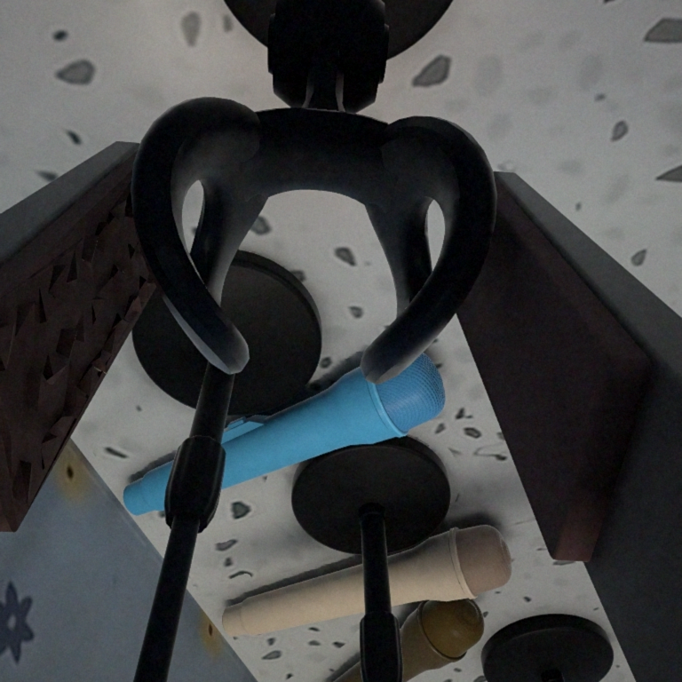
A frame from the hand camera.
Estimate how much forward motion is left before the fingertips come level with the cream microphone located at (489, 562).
25.6 cm.

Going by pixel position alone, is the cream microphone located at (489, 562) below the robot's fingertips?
Yes.

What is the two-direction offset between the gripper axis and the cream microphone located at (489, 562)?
11.1 cm to the right and 32.5 cm down.

